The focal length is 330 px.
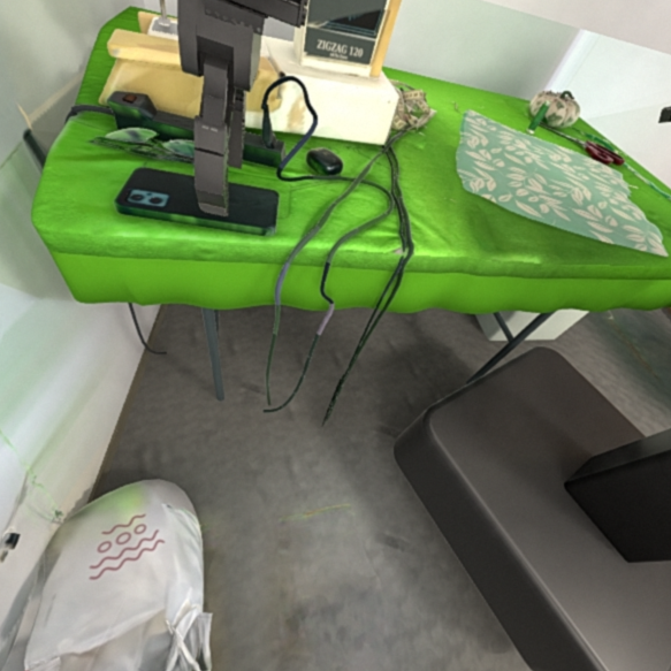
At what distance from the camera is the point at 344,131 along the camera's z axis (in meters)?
0.566

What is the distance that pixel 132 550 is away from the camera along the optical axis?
64.4 centimetres

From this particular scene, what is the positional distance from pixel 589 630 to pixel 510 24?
150.4 cm

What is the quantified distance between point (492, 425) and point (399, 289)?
52.1cm

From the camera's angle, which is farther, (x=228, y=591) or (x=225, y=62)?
(x=228, y=591)

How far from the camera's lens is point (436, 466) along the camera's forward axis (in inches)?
30.74

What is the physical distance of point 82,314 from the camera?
694 millimetres

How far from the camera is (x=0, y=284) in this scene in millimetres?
482

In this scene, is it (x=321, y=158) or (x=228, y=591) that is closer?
(x=321, y=158)

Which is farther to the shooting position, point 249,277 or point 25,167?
point 25,167

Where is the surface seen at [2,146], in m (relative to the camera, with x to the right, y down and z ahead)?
(-0.463, -0.261, 0.468)

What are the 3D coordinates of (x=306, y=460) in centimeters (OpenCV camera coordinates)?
(-8.5, 37.7, 98.6)

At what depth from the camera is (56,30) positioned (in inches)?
21.78

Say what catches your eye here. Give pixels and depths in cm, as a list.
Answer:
- cream measuring tape [418, 96]: 68.1 cm
- black smartphone [246, 215]: 39.6 cm
- white plastic bag [120, 571]: 62.0 cm
- green leaf-print fabric [536, 174]: 67.6 cm
- dark cord [328, 213]: 44.3 cm

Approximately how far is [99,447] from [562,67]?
1.784 metres

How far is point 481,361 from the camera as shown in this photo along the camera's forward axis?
4.492 ft

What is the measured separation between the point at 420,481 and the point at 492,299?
0.537 m

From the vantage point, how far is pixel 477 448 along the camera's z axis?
773mm
